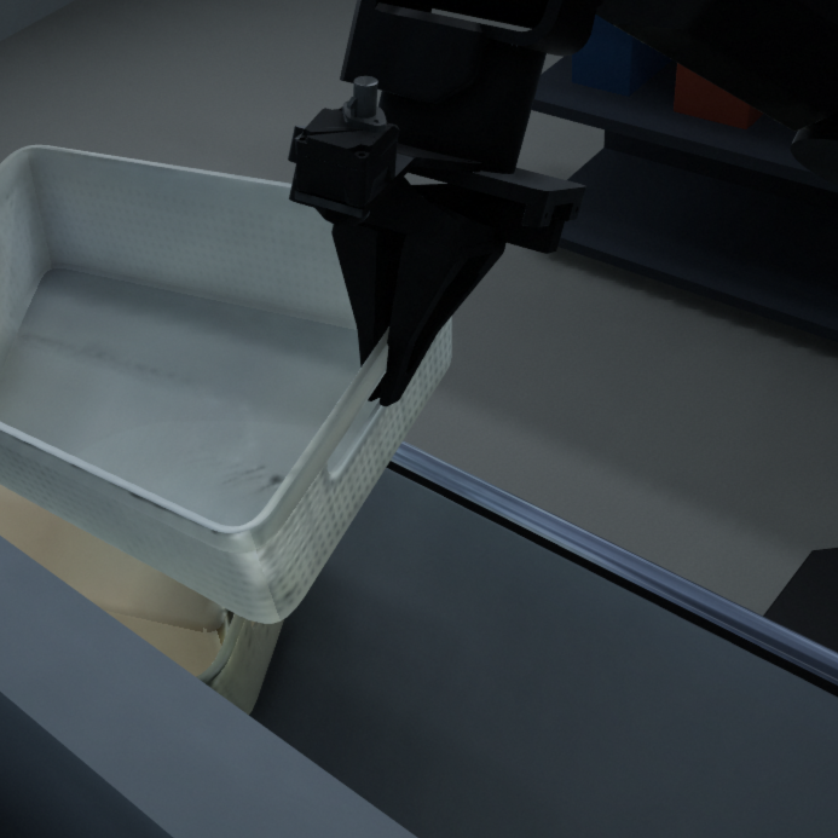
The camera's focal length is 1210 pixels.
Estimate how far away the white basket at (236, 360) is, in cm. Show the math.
Actual span ≈ 18.5 cm
Edges: (46, 510), (255, 177)
Span in pixels = √((255 − 46)² + (510 − 177)²) = 393 px
Depth = focal length × actual span / span in pixels = 1210 × 18.5 / 393 = 57.0 cm
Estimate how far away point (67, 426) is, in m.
0.587
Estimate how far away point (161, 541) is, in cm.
47.5
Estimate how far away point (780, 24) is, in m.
0.731
